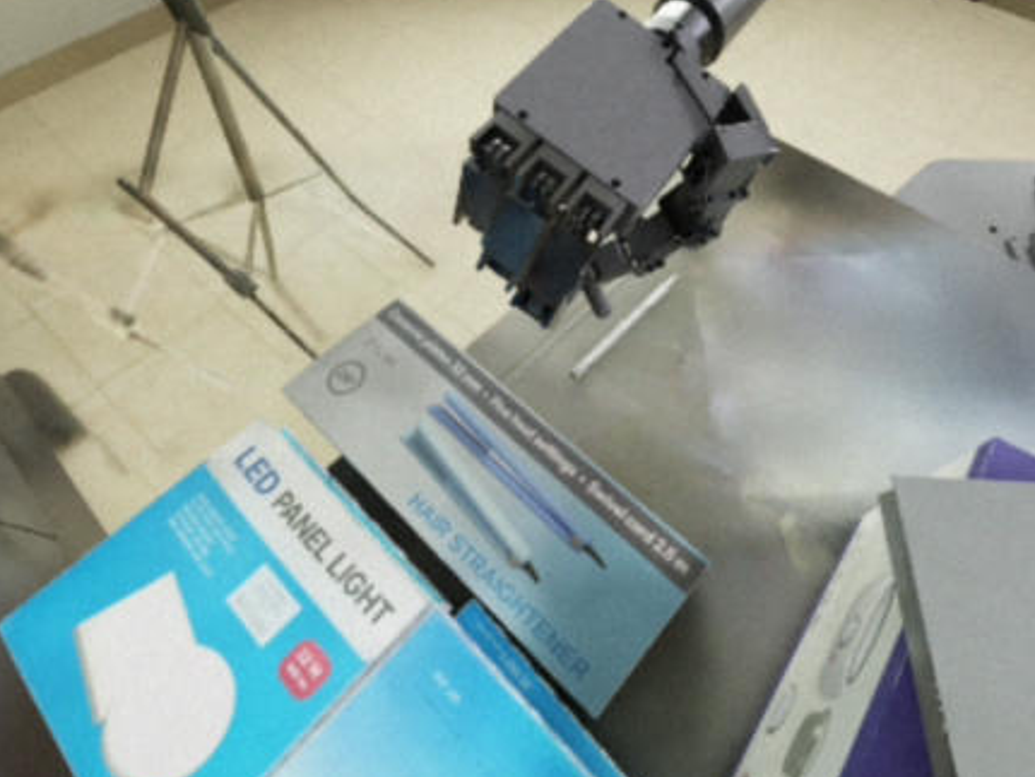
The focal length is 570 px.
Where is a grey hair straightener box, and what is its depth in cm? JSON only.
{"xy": [458, 434], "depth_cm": 38.1}
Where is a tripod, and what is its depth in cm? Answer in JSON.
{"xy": [186, 22], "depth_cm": 78.0}
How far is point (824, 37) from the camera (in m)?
1.880
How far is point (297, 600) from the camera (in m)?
0.320
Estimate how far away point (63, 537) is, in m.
0.944
